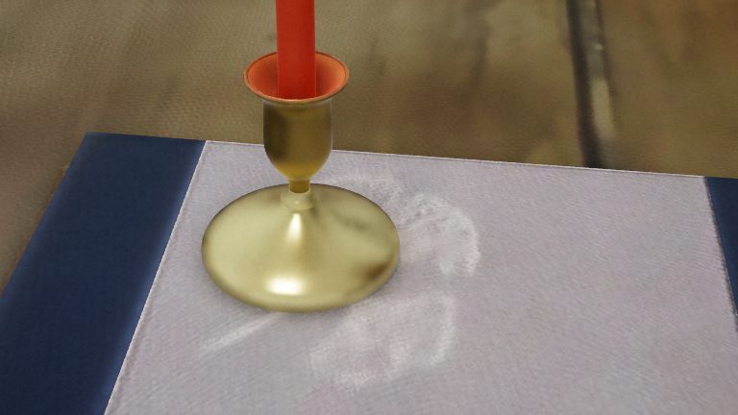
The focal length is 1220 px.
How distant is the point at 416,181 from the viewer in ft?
1.551

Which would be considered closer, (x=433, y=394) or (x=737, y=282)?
(x=433, y=394)

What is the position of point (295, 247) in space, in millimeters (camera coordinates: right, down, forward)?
(-25, 14, 414)

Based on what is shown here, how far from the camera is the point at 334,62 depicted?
15.84 inches

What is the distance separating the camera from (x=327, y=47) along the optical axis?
57.2cm

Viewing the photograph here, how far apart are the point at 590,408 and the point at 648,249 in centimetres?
8.7

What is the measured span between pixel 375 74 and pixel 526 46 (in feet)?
0.252

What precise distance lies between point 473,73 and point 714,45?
0.121m

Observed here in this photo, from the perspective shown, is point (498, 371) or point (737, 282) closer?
point (498, 371)

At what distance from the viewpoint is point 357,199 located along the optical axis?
1.460ft

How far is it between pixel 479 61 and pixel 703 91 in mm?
102

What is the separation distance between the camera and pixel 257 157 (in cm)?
48.5

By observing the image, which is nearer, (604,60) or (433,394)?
(433,394)

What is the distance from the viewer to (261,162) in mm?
482

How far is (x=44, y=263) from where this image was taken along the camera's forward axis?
42.7 centimetres

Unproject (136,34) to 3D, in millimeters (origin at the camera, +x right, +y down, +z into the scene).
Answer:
(-111, -83, 580)

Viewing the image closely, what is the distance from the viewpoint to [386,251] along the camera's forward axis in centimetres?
42.4
